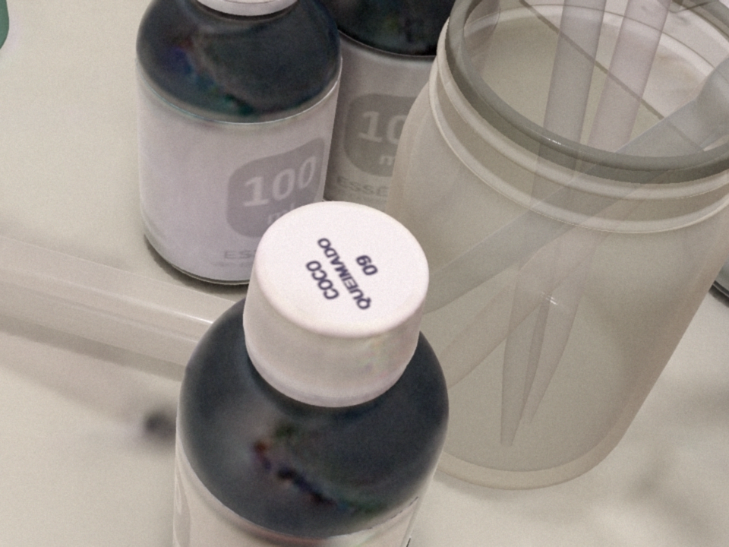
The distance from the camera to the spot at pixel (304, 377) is 16.9 cm.
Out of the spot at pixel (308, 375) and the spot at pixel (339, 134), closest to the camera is the spot at pixel (308, 375).
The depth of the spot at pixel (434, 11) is 26.1 cm.
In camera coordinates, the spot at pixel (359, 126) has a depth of 28.4 cm.
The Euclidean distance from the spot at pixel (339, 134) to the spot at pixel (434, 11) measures 4.5 cm.
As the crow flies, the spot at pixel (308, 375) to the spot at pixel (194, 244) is 11.6 cm.
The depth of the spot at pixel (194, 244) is 27.6 cm.
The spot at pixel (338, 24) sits 26.7 cm from the camera.
